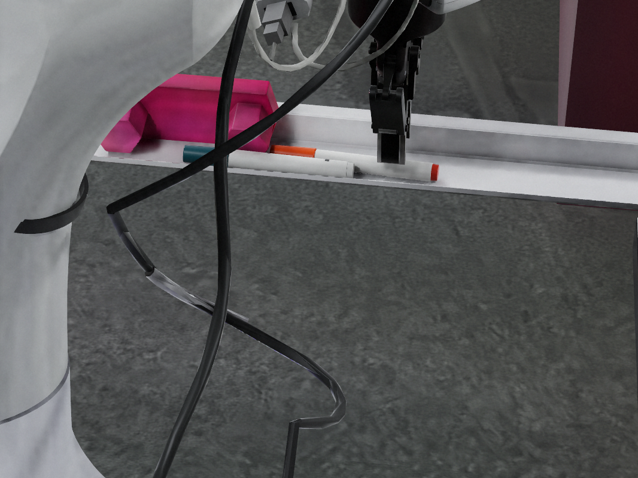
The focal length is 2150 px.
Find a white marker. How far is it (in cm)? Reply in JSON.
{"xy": [292, 161], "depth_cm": 170.0}
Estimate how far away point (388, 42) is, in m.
1.482
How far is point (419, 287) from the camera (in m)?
2.984
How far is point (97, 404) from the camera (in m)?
2.655
